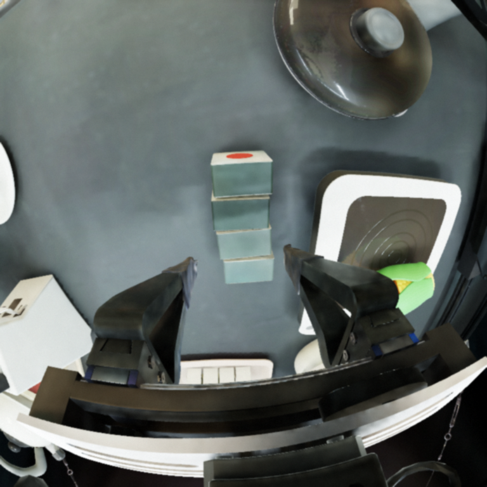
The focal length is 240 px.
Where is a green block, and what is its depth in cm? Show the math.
Position in the image: (245, 242)
Edges: (218, 246), (271, 238)
Apparent size = sqrt((271 - 218)^2 + (246 - 238)^2) = 54 px
Physical size: about 3.6 cm
Depth = focal length * physical size / apparent size = 240 * 3.6 / 54 = 16.0 cm
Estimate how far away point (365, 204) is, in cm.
15.1
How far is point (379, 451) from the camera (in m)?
0.295
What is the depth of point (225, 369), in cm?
30.0
